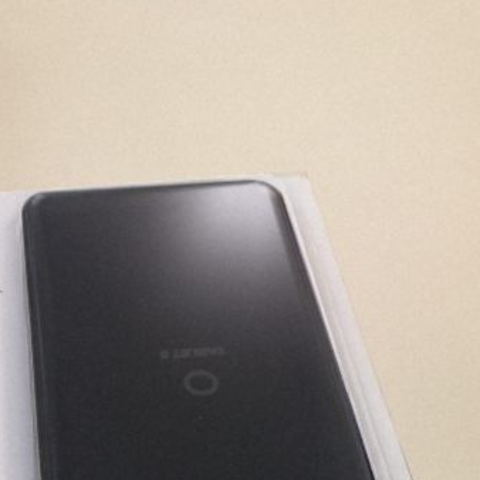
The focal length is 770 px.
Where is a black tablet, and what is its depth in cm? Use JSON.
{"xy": [144, 433], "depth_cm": 31.1}
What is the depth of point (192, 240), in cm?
37.0
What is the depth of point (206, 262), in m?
0.364
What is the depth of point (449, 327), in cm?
129.2
